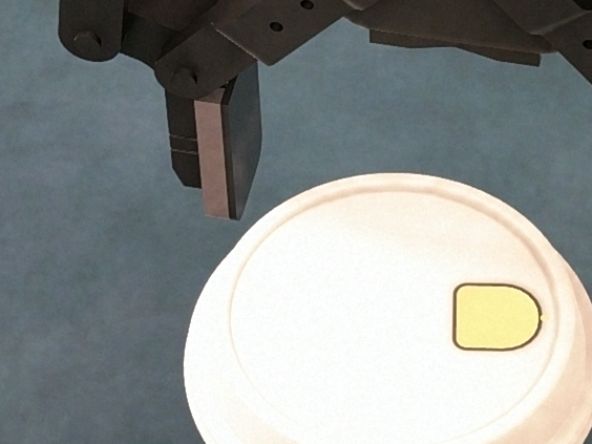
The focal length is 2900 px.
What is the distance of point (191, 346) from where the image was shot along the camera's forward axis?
55.1 cm

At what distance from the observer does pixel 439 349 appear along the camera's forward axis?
538 mm

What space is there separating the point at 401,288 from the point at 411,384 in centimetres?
2.2

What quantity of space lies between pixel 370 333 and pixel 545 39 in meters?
0.07

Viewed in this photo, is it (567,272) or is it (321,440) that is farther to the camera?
(567,272)

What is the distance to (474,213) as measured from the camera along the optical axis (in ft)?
1.83

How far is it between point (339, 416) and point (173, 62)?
0.07 m

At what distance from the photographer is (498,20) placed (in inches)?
20.12

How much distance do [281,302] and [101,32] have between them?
61 mm

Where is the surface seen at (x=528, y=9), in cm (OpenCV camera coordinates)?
(4.0, -3.6, 49.5)

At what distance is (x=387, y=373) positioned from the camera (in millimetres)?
535

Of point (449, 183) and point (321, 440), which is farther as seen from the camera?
point (449, 183)

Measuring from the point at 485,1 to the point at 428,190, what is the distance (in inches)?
2.46

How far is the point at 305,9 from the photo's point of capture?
20.12 inches

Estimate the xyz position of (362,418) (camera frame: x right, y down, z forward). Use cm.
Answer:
(1.2, 3.6, 52.8)

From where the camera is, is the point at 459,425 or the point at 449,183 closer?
the point at 459,425

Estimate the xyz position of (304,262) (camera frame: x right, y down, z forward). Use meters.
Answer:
(0.002, 0.008, 0.551)

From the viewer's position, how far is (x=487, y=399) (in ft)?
1.74

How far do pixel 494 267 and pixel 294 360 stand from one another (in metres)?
0.04

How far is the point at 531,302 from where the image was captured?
22.52 inches

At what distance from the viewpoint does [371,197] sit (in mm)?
561
